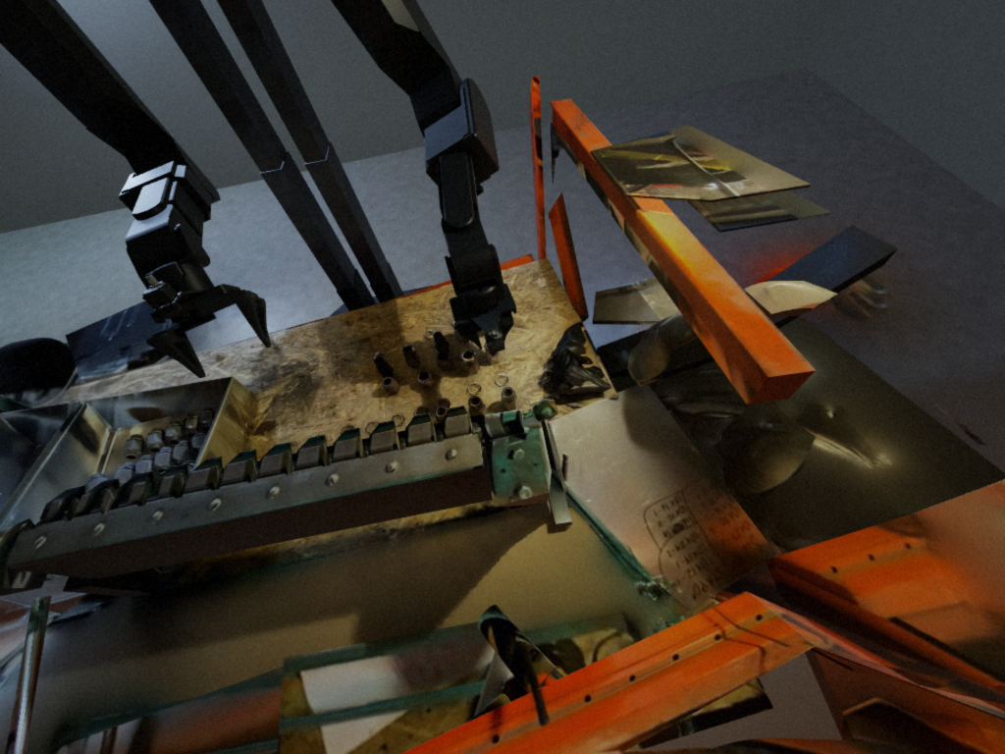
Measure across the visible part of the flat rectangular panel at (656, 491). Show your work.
Actual size ≈ 20.0 cm
Opposite edges: (601, 534), (702, 457)
Size in the image = sqrt((702 - 601)^2 + (534 - 457)^2) = 127 px
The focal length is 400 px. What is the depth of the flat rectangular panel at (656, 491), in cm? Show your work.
Depth = focal length * actual size / size in the image = 400 * 20.0 / 127 = 63.0 cm
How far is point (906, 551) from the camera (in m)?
0.453
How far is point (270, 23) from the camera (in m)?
0.672
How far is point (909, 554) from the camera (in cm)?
44.9
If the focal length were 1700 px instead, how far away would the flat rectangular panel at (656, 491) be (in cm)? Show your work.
Depth = focal length * actual size / size in the image = 1700 * 20.0 / 127 = 267.7 cm
